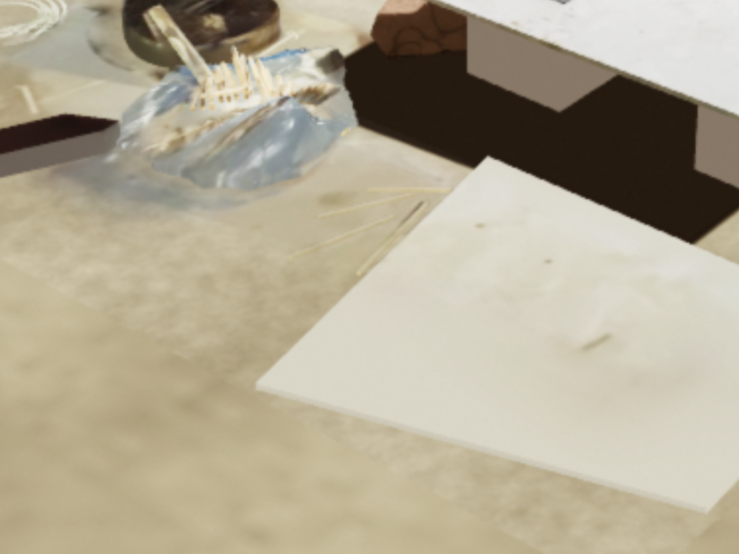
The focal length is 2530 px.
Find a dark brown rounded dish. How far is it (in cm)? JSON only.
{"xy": [217, 14], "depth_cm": 386.1}
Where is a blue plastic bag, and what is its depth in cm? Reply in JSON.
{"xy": [225, 144], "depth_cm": 355.0}
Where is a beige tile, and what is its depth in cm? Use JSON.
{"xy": [607, 351], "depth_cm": 320.5}
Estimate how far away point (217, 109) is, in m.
3.65
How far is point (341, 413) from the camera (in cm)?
310.4
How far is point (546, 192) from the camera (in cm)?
351.6
